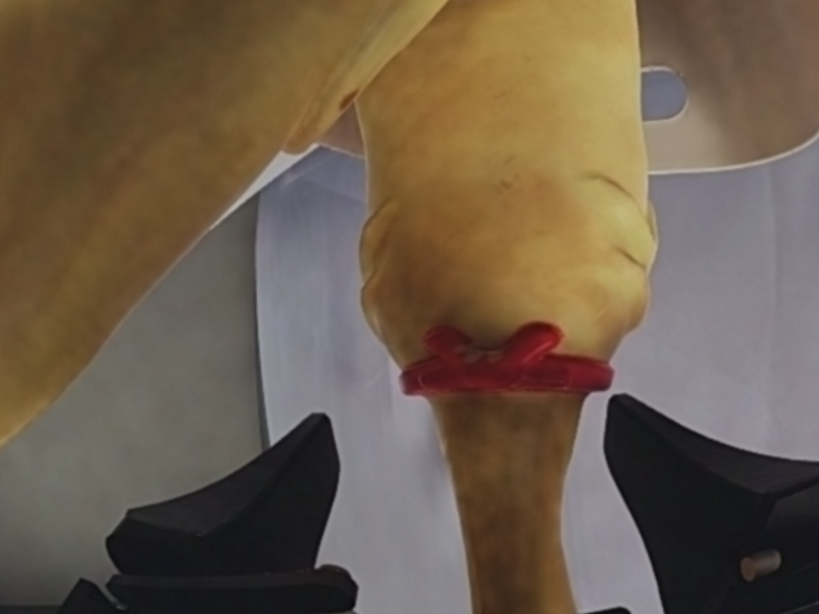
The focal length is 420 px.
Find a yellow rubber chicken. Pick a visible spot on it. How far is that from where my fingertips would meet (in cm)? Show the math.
Where the fingertips would meet: at (471, 436), depth ~ 11.9 cm
Yellow rubber chicken: at (540, 104), depth ~ 8.6 cm
Ahead = object depth - fingertip depth = 8.6 - 11.9 = -3.3 cm
Right of the fingertips ~ 1.5 cm
Down from the fingertips ~ -8.3 cm
Straight-line distance = sqrt(ahead**2 + right**2 + down**2) = sqrt((-3.3)**2 + 1.5**2 + (-8.3)**2) = 9.1 cm
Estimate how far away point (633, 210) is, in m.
0.084
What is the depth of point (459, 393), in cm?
8.2
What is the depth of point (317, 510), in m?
0.096
